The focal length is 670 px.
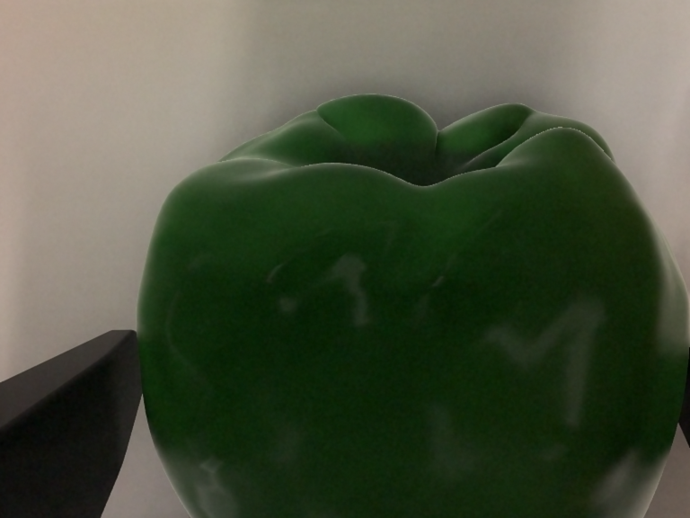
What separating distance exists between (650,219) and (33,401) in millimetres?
73

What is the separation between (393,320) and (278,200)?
1.8cm

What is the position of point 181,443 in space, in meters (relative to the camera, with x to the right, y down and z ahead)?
(-0.020, 0.022, 0.081)

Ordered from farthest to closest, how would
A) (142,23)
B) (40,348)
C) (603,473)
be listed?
(40,348) > (142,23) > (603,473)

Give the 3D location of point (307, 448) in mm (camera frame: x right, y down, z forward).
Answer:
(-4, 21, 75)

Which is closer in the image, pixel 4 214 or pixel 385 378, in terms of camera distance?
pixel 385 378

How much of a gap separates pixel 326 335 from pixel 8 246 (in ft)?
0.427

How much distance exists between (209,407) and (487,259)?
3.5 cm

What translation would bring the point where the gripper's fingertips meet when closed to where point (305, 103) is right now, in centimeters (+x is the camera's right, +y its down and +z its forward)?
(-1.8, -5.0, 3.5)

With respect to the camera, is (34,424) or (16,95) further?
(16,95)

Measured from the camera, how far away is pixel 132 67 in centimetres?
15.3

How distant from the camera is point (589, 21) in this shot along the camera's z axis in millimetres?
129

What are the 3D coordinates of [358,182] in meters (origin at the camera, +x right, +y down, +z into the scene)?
(0.002, -0.009, 0.075)

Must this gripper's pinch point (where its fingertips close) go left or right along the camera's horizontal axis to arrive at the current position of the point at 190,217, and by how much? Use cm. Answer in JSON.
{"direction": "left", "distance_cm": 2.7}

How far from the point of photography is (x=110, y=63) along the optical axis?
0.154 m

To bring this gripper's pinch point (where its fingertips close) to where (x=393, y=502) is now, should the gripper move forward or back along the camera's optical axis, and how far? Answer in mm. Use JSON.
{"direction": "back", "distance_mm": 33}

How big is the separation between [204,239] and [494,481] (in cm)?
4.2

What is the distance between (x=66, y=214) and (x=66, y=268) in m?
0.014

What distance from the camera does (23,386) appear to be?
0.273 ft

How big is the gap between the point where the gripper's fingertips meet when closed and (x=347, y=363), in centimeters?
3.9

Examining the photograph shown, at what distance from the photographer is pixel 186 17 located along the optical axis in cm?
14.8

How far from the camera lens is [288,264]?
0.070m

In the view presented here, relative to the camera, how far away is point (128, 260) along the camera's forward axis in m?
0.163

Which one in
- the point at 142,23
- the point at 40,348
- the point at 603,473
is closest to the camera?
the point at 603,473

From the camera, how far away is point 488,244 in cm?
6.9

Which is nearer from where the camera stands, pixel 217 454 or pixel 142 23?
pixel 217 454

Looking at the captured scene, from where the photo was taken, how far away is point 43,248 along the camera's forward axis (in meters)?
0.168
